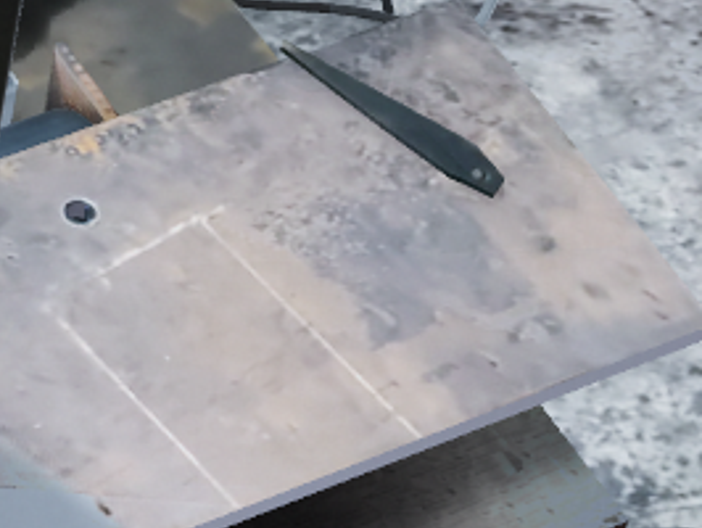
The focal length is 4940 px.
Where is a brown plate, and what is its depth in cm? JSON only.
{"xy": [67, 85], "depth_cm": 263.9}
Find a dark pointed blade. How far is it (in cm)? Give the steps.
Location: (357, 93)
Edges: (282, 41), (501, 187)
Size in the image = √((501 − 282)² + (187 − 41)²) = 263 px
True size ≈ 14.4 cm
Distance from the camera = focal length × true size / size in the image = 4940 × 14.4 / 263 = 270.5 cm
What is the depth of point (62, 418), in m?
2.46
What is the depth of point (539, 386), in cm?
250.1
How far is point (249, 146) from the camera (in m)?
2.58
